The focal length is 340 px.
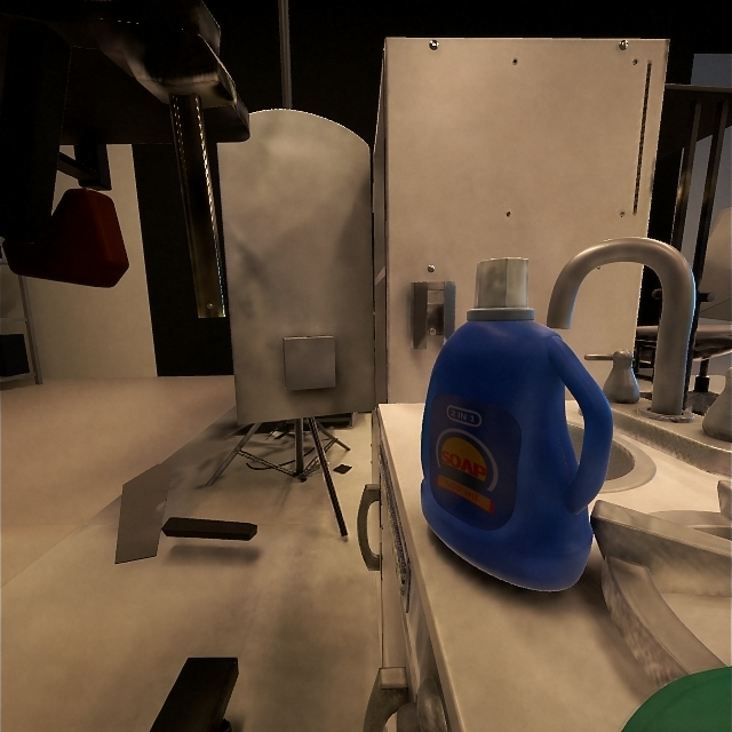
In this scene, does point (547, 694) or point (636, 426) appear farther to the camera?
point (636, 426)

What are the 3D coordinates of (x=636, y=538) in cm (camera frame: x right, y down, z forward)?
(10.0, 6.4, 12.6)

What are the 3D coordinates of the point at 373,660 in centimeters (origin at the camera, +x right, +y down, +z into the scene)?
(1.2, 46.0, 53.3)

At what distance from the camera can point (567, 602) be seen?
0.409ft

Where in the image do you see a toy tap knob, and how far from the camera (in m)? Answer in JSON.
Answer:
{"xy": [627, 383], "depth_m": 0.318}

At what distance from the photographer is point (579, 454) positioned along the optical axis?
307 mm

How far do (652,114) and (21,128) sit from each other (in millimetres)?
547

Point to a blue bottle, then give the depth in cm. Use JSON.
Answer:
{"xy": [517, 437], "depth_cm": 12.1}

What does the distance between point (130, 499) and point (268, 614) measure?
0.65 metres

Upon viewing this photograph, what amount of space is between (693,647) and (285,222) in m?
0.61

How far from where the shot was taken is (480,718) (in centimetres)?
8.9

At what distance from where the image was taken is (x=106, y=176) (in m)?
0.39

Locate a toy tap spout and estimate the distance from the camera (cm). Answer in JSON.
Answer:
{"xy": [682, 275], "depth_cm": 26.0}

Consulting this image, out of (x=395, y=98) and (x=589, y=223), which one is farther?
(x=589, y=223)

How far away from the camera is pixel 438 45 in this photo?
0.34m

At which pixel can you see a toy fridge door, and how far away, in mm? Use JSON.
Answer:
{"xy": [275, 276], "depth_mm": 576}

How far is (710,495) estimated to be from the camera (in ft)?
0.64

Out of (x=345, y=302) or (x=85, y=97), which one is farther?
(x=345, y=302)

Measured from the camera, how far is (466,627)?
0.12 m

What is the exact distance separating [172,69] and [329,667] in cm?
71.2

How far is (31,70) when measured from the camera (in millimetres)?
197
